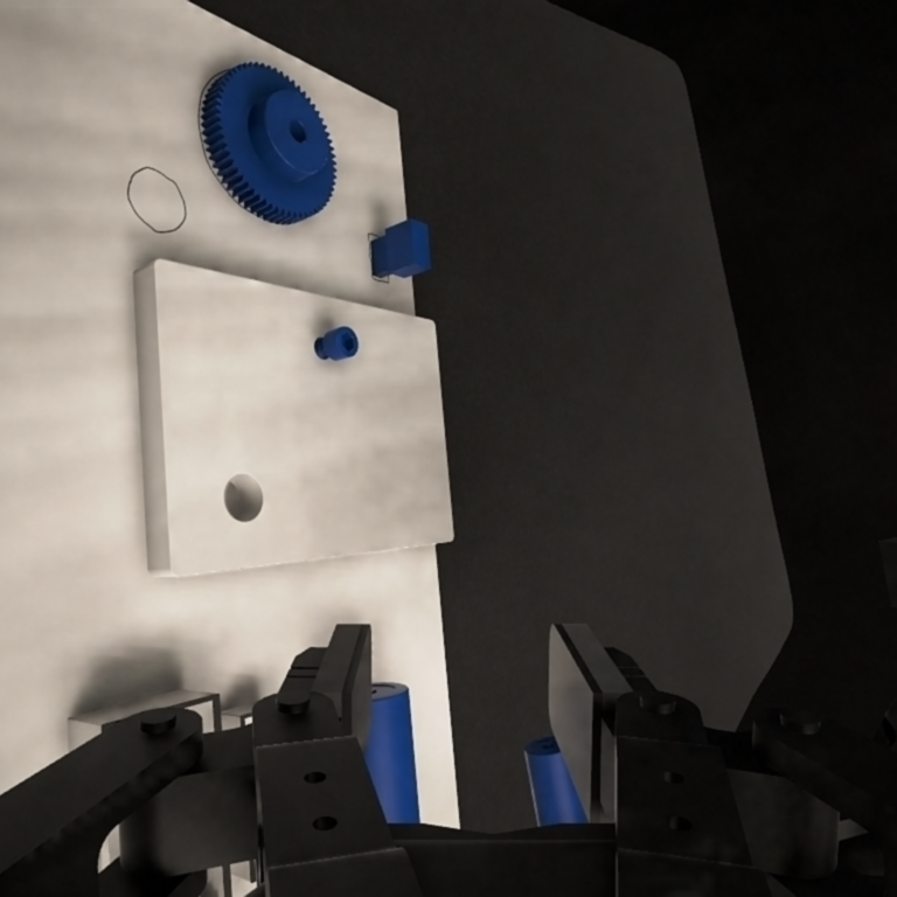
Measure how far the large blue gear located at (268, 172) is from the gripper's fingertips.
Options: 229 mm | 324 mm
229 mm
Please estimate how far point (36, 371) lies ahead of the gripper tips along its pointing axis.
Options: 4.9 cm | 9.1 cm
9.1 cm
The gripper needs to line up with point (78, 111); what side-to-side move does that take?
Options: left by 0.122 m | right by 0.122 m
left by 0.122 m
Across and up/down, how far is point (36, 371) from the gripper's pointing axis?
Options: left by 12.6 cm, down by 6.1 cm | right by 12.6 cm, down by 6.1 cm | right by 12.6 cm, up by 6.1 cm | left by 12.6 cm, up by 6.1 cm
left by 12.6 cm, up by 6.1 cm
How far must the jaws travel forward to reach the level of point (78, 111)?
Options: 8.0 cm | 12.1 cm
12.1 cm
